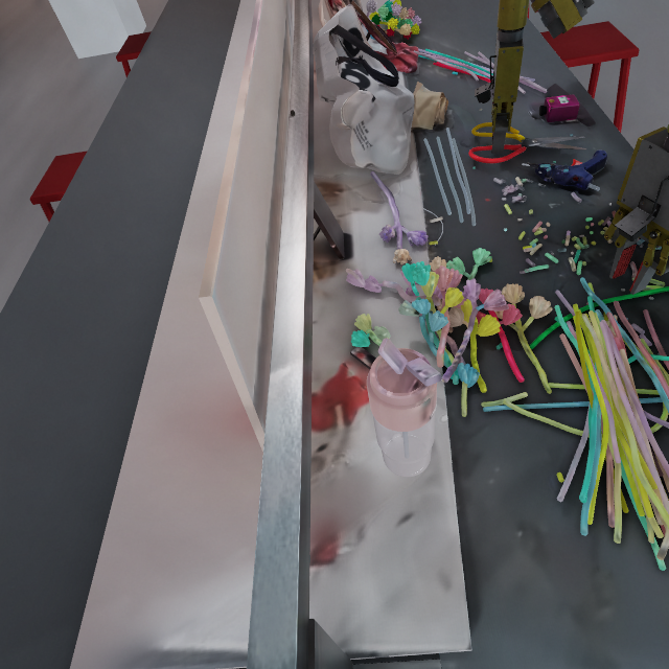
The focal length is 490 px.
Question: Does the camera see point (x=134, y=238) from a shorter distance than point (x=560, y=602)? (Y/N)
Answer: N

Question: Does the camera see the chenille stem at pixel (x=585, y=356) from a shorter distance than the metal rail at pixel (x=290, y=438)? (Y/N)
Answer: N

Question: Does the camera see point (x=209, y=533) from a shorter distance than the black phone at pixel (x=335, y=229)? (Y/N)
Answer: Y

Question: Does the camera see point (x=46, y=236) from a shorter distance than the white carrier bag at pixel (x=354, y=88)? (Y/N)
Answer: N

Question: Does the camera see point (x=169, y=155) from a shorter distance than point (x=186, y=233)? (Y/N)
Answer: N

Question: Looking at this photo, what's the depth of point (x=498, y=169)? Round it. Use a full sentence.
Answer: From the viewpoint of this photo, point (x=498, y=169) is 101 cm away.

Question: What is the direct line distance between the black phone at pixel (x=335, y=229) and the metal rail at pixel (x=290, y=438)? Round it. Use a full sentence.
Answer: The segment joining the black phone at pixel (x=335, y=229) and the metal rail at pixel (x=290, y=438) has a length of 59 cm.

